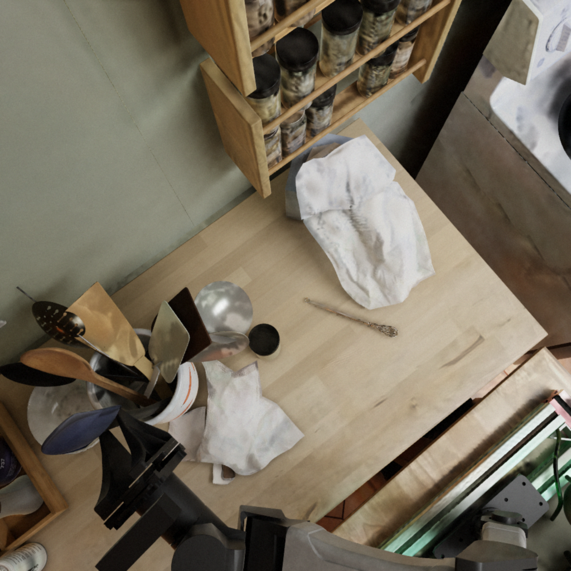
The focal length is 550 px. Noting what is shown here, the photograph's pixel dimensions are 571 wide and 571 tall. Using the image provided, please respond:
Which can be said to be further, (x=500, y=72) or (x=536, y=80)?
(x=536, y=80)

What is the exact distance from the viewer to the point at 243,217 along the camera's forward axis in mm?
1027

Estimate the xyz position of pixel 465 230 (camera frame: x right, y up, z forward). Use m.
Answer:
(0.483, 0.148, 1.481)

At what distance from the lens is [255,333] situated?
2.873 feet

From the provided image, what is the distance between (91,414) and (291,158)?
430mm

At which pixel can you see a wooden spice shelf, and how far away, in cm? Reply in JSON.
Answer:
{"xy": [251, 154], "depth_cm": 69.6}

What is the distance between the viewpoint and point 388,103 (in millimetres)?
1155

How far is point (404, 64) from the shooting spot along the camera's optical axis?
81.8 centimetres

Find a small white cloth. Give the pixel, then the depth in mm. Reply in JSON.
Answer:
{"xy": [240, 435], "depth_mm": 905}

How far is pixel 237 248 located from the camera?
1.015 metres

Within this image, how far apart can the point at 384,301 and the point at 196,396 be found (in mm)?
365

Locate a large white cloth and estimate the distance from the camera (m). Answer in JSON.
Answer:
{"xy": [347, 179], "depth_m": 0.871}

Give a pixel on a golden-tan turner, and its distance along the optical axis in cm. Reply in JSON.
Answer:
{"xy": [103, 314], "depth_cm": 77.9}

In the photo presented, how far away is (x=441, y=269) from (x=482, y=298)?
8.7cm

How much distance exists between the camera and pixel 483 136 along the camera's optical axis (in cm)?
114.0

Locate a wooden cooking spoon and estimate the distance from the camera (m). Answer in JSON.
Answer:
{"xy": [64, 367], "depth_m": 0.738}

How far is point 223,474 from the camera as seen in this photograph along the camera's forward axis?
93.0 cm

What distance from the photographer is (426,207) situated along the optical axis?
3.361ft

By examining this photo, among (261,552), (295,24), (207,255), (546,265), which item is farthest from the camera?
(546,265)

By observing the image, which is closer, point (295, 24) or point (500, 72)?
point (295, 24)

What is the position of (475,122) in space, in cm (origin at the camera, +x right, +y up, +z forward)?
(38.9, 33.2, 113.1)

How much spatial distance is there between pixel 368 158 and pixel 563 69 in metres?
0.504

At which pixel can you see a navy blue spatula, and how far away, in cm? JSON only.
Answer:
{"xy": [68, 441], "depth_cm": 60.1}
